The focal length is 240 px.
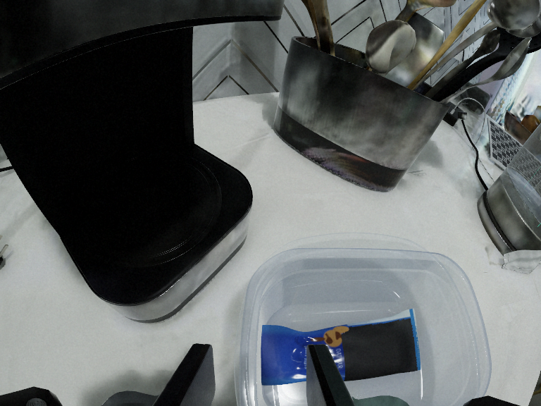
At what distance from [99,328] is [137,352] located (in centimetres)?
3.6

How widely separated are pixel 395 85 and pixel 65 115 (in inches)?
10.81

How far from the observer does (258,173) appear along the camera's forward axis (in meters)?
0.27

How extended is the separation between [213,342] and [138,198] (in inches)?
4.57

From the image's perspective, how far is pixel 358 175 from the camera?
27.1cm

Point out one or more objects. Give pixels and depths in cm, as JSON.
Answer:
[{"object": "grey utensil", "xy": [393, 46], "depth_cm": 19.0}, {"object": "large steel ladle", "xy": [468, 43], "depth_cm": 15.5}, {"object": "wooden turner", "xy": [439, 53], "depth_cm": 19.1}, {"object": "steel utensil holder", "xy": [318, 104], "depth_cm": 24.8}]

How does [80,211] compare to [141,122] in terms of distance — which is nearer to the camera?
[80,211]

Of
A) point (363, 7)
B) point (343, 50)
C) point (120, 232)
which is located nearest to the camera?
point (120, 232)

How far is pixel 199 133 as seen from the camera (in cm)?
30.6

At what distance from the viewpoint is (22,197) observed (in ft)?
0.62

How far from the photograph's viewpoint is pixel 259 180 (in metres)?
0.26

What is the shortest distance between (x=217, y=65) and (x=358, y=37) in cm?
31.0

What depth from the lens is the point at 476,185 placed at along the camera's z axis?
0.35 meters

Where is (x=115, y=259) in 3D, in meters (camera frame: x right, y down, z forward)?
(-0.096, 0.035, 0.127)

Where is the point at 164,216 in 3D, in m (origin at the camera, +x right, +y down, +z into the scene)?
(-0.072, 0.009, 0.155)

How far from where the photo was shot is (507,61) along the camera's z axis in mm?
111

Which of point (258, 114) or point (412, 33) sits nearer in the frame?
point (412, 33)

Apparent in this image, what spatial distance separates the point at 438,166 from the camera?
35.6 centimetres
